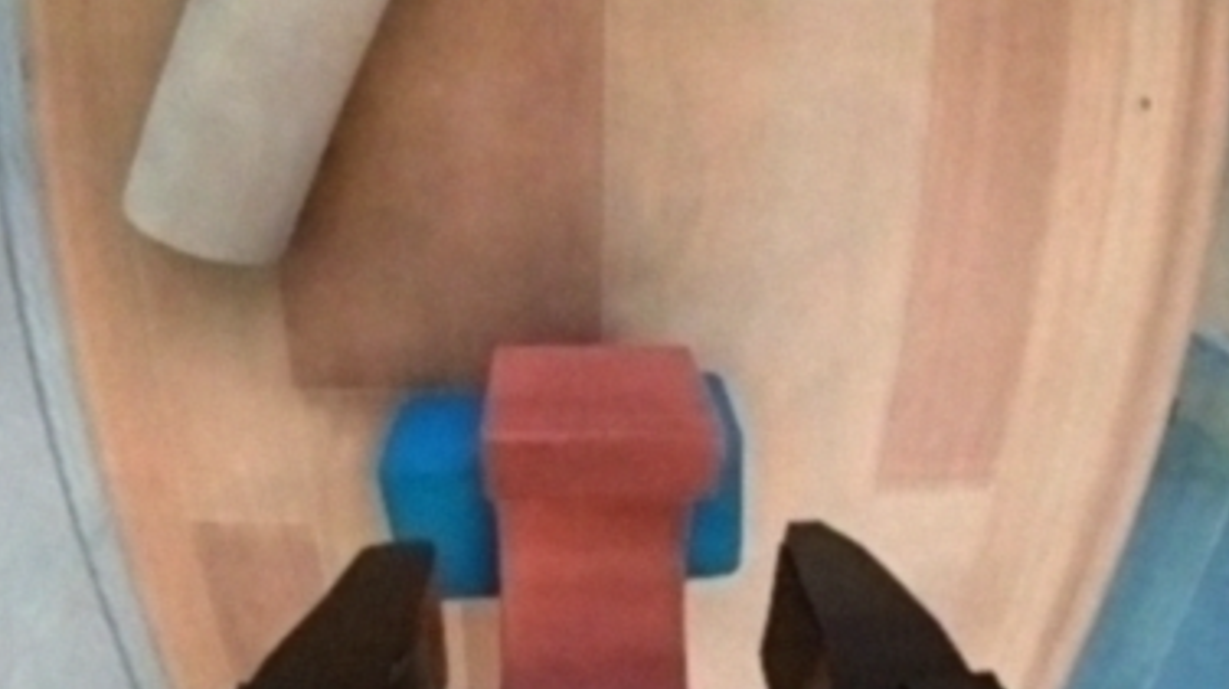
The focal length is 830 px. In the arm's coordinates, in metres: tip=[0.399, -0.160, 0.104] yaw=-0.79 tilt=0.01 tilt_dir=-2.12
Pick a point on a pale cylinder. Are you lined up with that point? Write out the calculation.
Pale cylinder: at (259, 102)
Spot straight below the gripper: (599, 542)
Offset right in the picture ≈ -0.048 m
Offset up in the picture ≈ 0.065 m
Picture right, in the arm's axes = (cos(yaw), sin(yaw)) = (cos(-0.79), sin(-0.79)) = (0.704, -0.710)
Picture up, in the arm's axes = (-sin(yaw), cos(yaw)) = (0.710, 0.704)
Move = offset right · picture right + offset up · picture up = -0.048 · (0.704, -0.710) + 0.065 · (0.710, 0.704) = (0.012, 0.080) m
Target = tip + move = (0.399, -0.160) + (0.012, 0.080) = (0.411, -0.080) m
Length of the move = √(0.012² + 0.080²) = 0.081 m
Lined up (within 0.02 m)? 0.081 ≥ 0.02, so no
